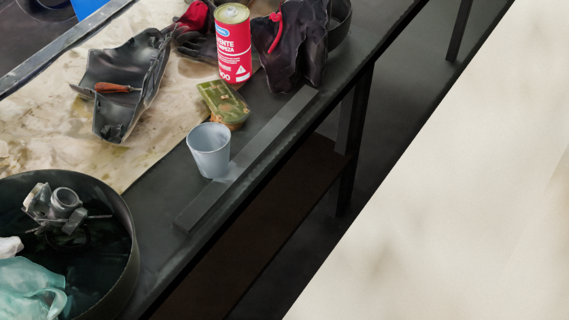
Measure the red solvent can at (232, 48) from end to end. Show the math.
Actual size ≈ 20.4 cm
Edge pixels: (231, 2), (234, 84)
Size in the image = √((234 − 231)² + (84 − 2)²) = 82 px
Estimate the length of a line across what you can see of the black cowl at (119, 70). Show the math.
Actual size ≈ 21.1 cm
Edge pixels: (87, 52), (157, 91)
Size in the image = √((157 − 87)² + (91 − 52)²) = 80 px
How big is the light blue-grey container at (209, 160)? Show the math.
Actual size ≈ 12.0 cm
Edge pixels: (201, 123), (225, 172)
Size in the image = √((225 − 201)² + (172 − 123)²) = 55 px
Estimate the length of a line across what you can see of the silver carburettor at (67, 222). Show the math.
Actual size ≈ 14.9 cm
Edge pixels: (26, 197), (91, 238)
Size in the image = √((91 − 26)² + (238 − 197)²) = 77 px
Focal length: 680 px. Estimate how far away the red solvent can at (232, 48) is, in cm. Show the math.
Depth = focal length × actual size ÷ size in the image = 680 × 20.4 ÷ 82 = 169.2 cm
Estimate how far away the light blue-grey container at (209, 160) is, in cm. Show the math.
Depth = focal length × actual size ÷ size in the image = 680 × 12.0 ÷ 55 = 148.4 cm
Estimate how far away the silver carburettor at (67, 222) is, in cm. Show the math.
Depth = focal length × actual size ÷ size in the image = 680 × 14.9 ÷ 77 = 131.6 cm
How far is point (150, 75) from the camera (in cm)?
154.3
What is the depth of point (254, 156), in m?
1.55
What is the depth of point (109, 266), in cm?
134.5
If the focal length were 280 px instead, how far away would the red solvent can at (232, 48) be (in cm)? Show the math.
Depth = focal length × actual size ÷ size in the image = 280 × 20.4 ÷ 82 = 69.7 cm
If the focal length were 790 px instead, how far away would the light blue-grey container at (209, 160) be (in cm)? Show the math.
Depth = focal length × actual size ÷ size in the image = 790 × 12.0 ÷ 55 = 172.4 cm
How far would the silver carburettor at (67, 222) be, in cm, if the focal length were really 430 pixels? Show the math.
Depth = focal length × actual size ÷ size in the image = 430 × 14.9 ÷ 77 = 83.2 cm
